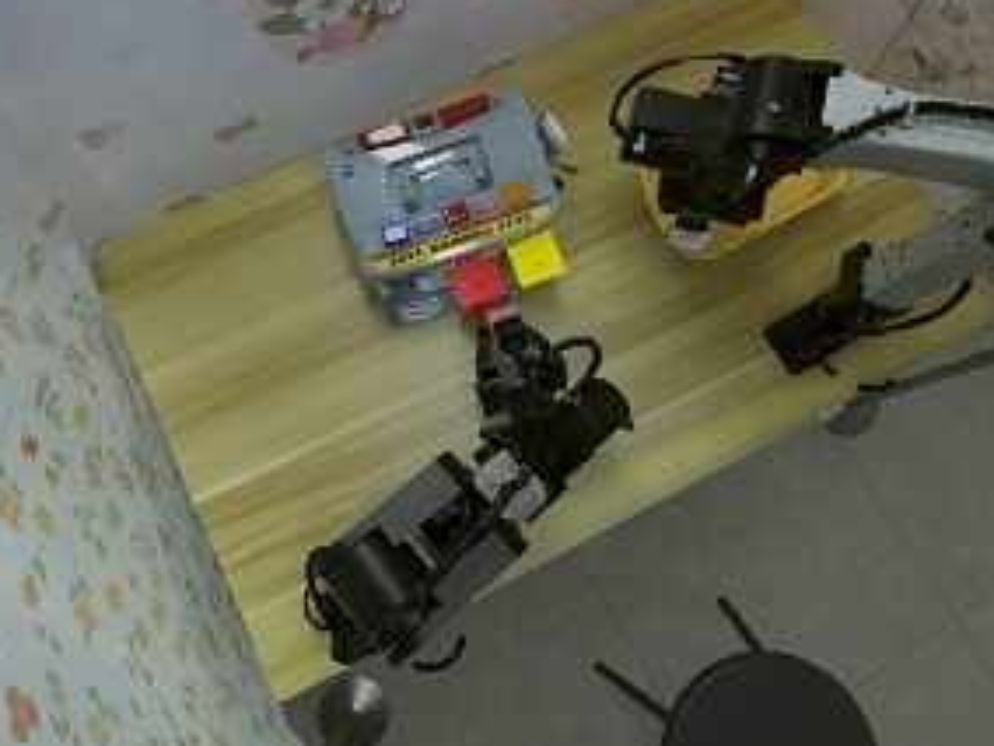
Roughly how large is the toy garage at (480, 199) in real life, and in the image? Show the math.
Physical size ~ 23.0 cm
Edges: (353, 242), (552, 175)
Apparent size = sqrt((552 - 353)**2 + (242 - 175)**2) = 210 px
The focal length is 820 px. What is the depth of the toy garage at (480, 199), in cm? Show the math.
Distance from the camera = focal length * physical size / apparent size = 820 * 23.0 / 210 = 89.8 cm
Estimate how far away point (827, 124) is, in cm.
59.3
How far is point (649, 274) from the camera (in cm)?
102.5
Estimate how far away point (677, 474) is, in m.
0.97
